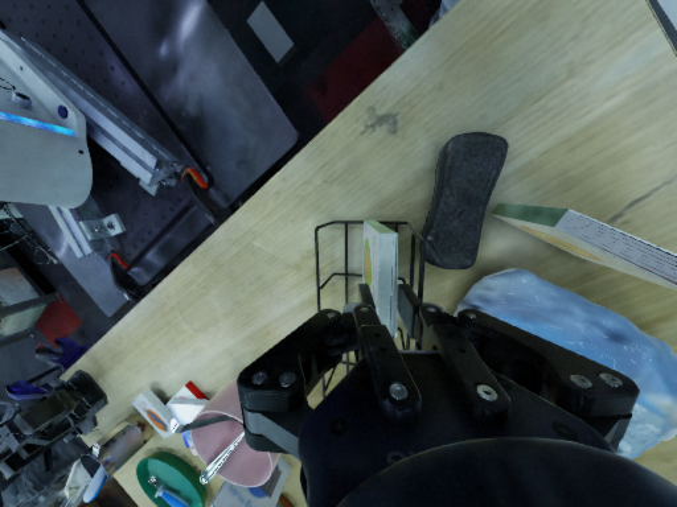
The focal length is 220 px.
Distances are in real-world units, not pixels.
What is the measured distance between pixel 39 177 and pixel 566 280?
24.61 inches

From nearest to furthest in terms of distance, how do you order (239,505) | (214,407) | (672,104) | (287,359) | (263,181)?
(287,359) → (672,104) → (214,407) → (239,505) → (263,181)

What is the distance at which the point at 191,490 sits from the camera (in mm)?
509

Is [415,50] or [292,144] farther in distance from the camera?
[292,144]

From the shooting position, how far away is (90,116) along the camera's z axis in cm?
31.9

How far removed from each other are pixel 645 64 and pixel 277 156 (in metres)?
0.369

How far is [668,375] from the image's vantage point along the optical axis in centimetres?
15.2

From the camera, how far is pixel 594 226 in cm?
13.3

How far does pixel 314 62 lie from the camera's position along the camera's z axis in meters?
0.912

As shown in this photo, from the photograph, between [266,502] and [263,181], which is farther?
[263,181]

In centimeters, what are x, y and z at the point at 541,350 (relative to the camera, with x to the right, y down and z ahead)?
(7.9, 3.8, 8.8)

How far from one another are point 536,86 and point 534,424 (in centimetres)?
26.8

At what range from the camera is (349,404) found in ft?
0.226

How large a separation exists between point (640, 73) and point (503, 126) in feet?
0.320

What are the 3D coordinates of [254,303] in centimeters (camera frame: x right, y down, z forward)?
(-12.6, 7.5, 33.8)

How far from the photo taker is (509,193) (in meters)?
0.224

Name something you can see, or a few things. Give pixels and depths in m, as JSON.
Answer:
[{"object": "white board book", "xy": [161, 417], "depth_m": 0.429}, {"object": "green plate", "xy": [154, 466], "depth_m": 0.524}, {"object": "small book", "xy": [594, 236], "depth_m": 0.134}, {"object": "black block", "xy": [455, 201], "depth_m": 0.211}, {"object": "metal utensil", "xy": [202, 478], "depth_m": 0.308}]

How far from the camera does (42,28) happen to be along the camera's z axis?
0.345 metres
